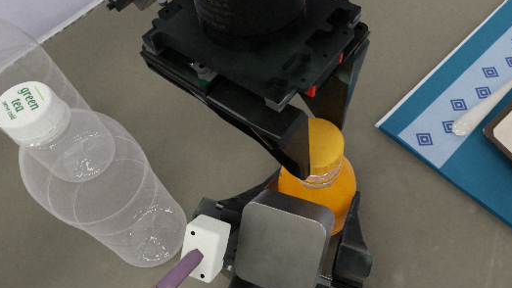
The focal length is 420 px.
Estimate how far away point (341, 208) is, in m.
0.332
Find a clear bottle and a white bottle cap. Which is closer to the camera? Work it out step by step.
Clear bottle: pixel (108, 203), depth ≈ 26.0 cm
White bottle cap: pixel (39, 105), depth ≈ 21.6 cm
Comparison: 21.6 < 26.0
Closer to the camera: white bottle cap
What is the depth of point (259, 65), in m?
0.208
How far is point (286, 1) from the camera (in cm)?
19.6
